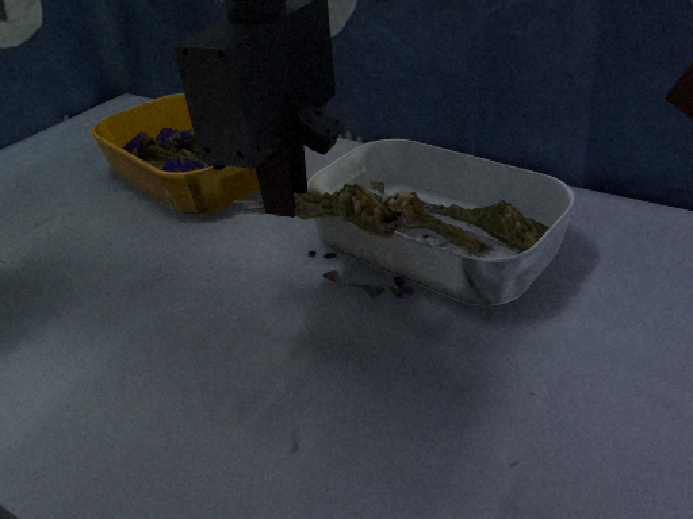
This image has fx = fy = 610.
* **camera-to-spot at <379, 188> distance:** 678 mm.
* **est. distance the spot at <87, 91> to the spot at <291, 19>:** 692 mm.
* **camera-to-spot at <399, 99> distance:** 772 mm.
